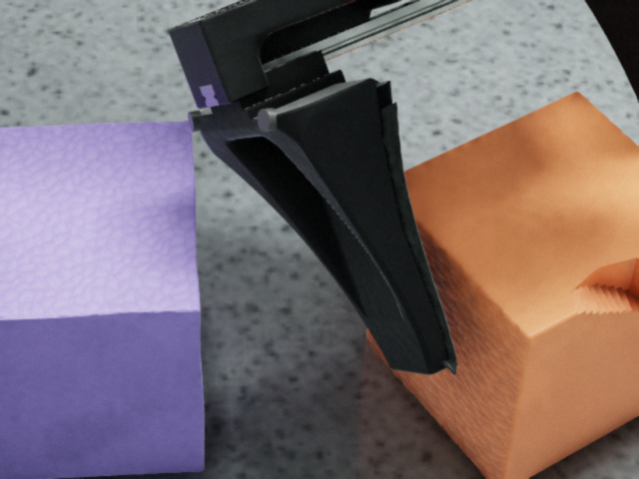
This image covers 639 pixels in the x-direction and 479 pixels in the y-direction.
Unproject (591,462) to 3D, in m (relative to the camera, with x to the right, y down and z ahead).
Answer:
(0.068, 0.056, 0.453)

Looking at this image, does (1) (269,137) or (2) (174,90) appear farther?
(2) (174,90)

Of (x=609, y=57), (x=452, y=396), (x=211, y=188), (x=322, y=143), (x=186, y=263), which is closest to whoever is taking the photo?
(x=322, y=143)

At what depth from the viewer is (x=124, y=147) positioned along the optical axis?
0.436 metres

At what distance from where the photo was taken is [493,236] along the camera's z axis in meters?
0.423

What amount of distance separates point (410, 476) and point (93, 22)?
19.2cm

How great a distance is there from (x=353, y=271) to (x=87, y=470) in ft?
0.276

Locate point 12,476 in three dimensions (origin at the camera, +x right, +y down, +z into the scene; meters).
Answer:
(-0.075, 0.058, 0.441)

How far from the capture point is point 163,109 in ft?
1.756

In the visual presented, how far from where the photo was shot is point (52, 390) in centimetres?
41.8

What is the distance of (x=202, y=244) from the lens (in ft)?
1.636

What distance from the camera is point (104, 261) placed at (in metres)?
0.410

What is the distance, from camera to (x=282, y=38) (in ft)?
1.315

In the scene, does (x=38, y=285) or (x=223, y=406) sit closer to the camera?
(x=38, y=285)

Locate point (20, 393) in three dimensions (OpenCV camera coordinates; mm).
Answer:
(-69, 36, 418)

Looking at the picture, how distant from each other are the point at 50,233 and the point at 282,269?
0.307 feet

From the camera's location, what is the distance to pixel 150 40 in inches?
21.89

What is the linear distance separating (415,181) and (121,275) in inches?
3.00

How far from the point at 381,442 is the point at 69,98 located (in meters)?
0.153

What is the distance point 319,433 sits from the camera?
0.456 meters

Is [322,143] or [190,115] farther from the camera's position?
[190,115]

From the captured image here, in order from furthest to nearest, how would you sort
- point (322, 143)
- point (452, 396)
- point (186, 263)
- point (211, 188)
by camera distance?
point (211, 188)
point (452, 396)
point (186, 263)
point (322, 143)

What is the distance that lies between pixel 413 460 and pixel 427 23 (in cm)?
16.8
